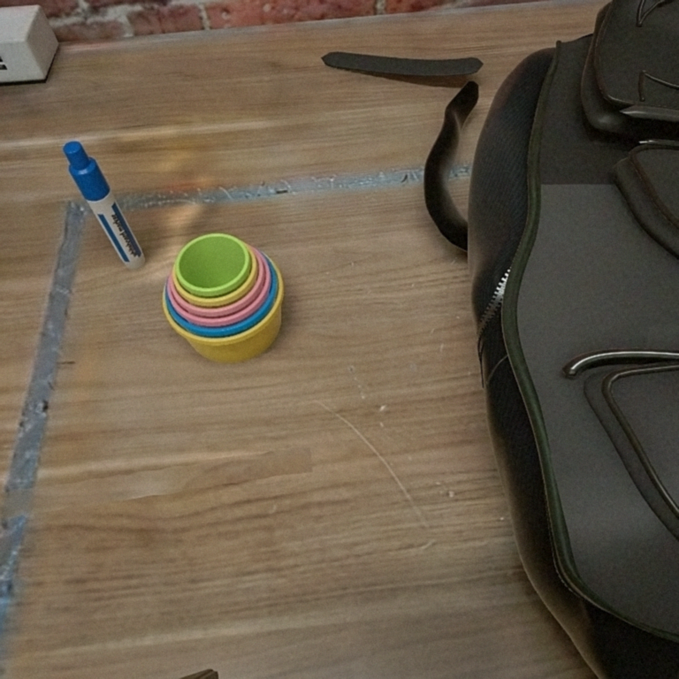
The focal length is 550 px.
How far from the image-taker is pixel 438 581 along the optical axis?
0.328 metres

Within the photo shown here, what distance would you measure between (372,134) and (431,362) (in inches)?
10.07

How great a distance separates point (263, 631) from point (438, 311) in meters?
0.250

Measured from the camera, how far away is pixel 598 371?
262 mm

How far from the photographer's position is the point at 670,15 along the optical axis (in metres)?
0.345

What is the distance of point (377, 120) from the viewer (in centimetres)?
54.6

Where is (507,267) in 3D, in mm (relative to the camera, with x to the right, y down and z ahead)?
(95, -41, 310)

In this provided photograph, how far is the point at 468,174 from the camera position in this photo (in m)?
0.503

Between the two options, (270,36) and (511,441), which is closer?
(511,441)

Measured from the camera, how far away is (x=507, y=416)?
291 millimetres

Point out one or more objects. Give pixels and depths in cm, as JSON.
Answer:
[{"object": "yellow cylinder", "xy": [239, 342], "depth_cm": 38.0}]

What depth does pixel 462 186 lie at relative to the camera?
0.495 meters

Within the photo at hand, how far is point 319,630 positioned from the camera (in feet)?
1.037

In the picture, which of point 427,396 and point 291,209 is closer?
point 427,396

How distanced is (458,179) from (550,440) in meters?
0.315

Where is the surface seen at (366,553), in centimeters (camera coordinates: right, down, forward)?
(1.7, 13.1, 33.7)

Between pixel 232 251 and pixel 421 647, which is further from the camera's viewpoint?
pixel 232 251

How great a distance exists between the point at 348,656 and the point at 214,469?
0.140 meters
